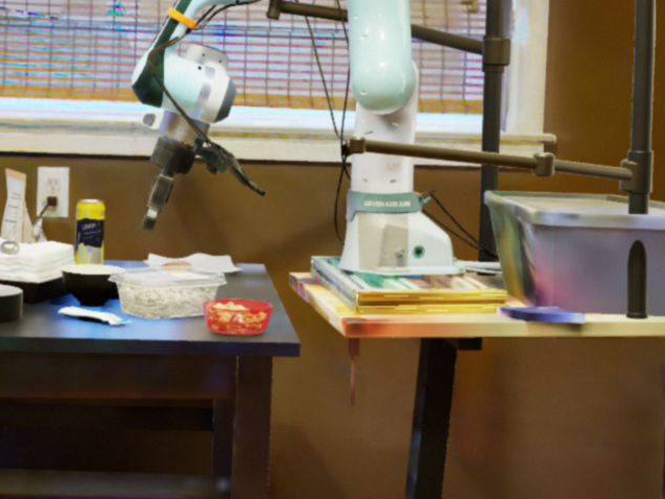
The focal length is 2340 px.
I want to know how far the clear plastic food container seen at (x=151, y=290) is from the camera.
Approximately 4.03 m.

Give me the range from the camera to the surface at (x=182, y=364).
It's 3.88 m away.

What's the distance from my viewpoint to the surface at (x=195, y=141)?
I'd say 4.21 m.

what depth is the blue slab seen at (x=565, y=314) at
It's about 3.87 m away.

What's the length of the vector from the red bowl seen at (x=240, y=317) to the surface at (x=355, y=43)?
Close to 0.54 m.

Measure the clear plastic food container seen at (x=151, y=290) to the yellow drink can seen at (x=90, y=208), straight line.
I get 0.55 m.

